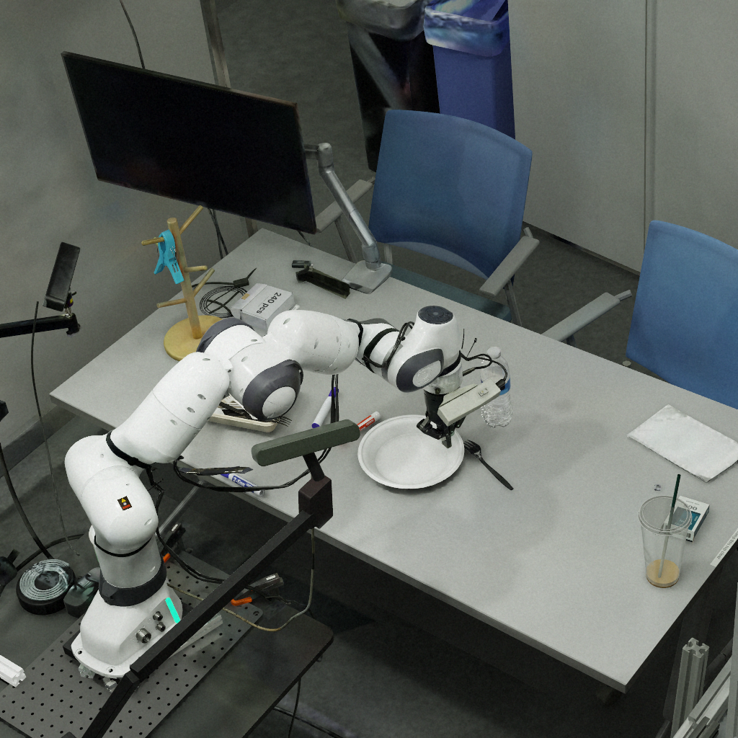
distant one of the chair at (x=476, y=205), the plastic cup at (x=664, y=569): the chair
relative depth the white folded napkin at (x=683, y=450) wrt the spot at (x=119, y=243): -1.20 metres
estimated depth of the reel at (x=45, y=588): 3.05 metres
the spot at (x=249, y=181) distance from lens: 3.66 metres
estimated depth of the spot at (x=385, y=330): 3.03 metres
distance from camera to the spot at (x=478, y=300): 4.14 metres
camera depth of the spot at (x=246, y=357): 2.70 metres
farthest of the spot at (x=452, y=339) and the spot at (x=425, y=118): the spot at (x=425, y=118)
